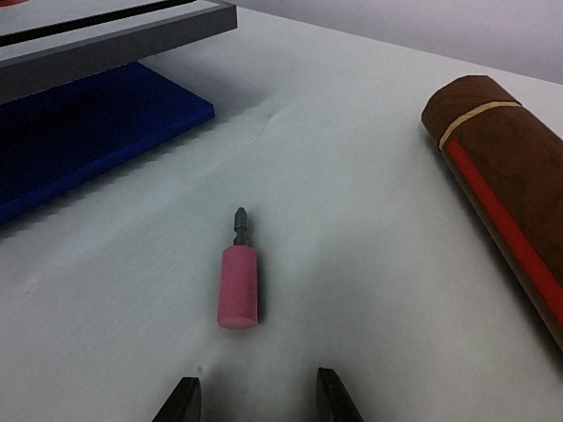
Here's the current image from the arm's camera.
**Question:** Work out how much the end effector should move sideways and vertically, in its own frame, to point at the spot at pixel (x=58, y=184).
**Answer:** The gripper should go 11.5 cm left and 5.1 cm up.

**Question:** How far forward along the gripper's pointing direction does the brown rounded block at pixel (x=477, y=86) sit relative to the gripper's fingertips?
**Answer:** 10.9 cm in the pointing direction.

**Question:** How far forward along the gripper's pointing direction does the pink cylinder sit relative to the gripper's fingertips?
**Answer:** 2.0 cm in the pointing direction.

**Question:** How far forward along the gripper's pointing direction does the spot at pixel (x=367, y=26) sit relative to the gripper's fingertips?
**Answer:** 35.0 cm in the pointing direction.

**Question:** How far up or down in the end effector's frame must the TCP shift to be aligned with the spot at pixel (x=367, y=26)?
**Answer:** The gripper should go 21.0 cm up.

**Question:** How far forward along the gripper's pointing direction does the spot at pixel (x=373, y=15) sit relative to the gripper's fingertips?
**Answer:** 34.0 cm in the pointing direction.

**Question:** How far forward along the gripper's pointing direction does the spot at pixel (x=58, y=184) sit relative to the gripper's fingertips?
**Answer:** 8.7 cm in the pointing direction.

